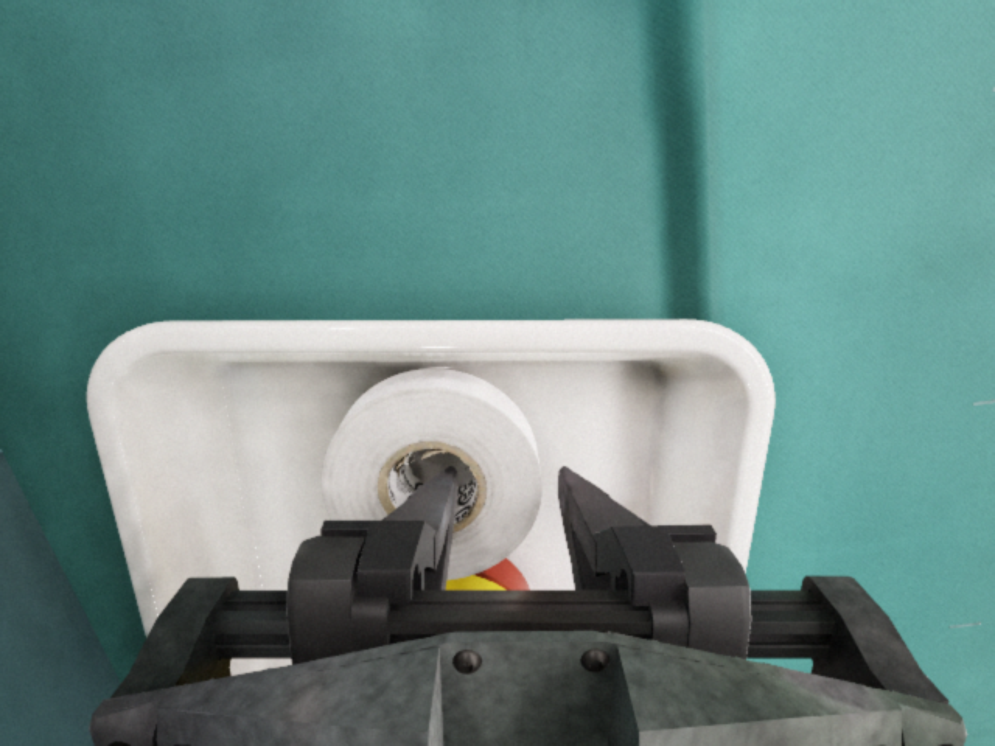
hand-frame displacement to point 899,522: Right: 0.163 metres, down: 0.031 metres and forward: 0.022 metres
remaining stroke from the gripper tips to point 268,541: 0.030 metres
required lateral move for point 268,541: Left
